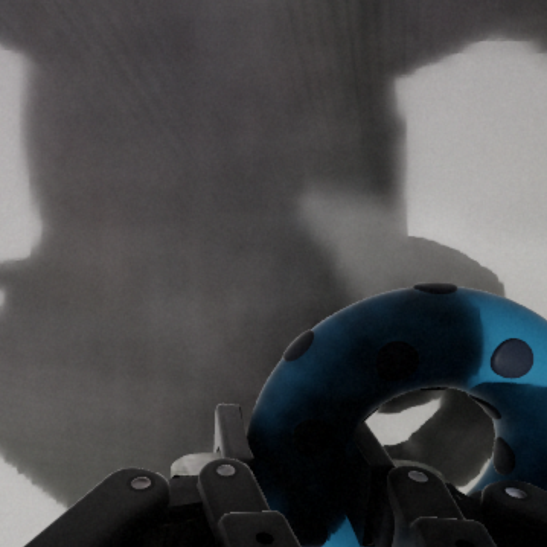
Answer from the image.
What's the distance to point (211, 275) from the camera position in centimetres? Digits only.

18.2

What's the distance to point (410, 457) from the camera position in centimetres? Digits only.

20.4

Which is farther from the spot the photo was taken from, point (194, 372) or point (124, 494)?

point (194, 372)

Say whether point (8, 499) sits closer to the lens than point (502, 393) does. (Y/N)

N

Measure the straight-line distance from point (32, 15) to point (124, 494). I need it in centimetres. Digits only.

13.4

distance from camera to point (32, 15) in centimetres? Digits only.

16.2

